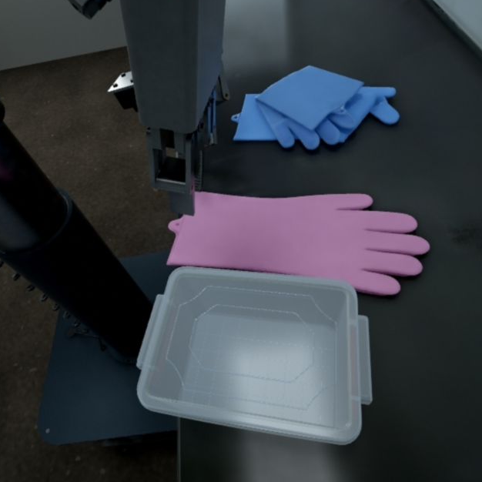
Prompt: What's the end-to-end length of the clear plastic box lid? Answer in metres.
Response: 0.203 meters

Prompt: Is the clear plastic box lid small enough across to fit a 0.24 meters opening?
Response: yes

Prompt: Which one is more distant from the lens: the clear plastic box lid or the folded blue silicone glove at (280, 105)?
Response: the folded blue silicone glove

